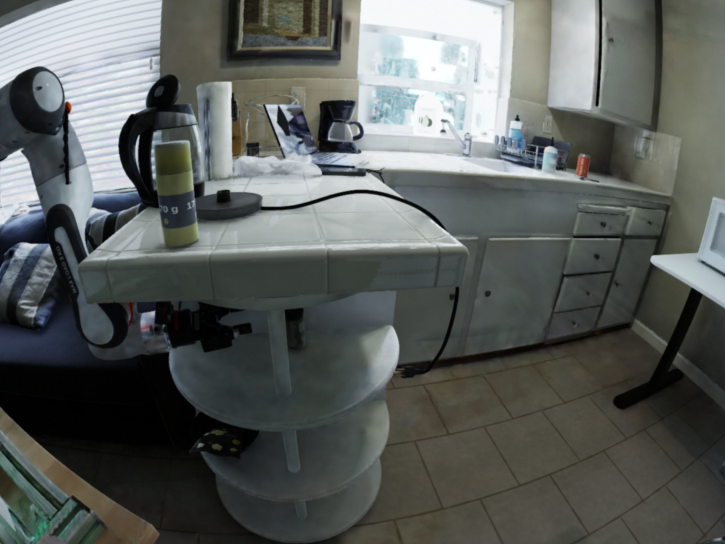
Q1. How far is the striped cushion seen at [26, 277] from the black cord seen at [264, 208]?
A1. ~123.4 cm.

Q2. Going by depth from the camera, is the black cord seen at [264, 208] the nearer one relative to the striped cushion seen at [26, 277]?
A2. Yes.

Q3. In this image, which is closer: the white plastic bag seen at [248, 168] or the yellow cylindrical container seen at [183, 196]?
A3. The yellow cylindrical container.

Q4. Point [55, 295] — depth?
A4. ~108.7 cm.

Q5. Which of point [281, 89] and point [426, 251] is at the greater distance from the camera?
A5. Point [281, 89].

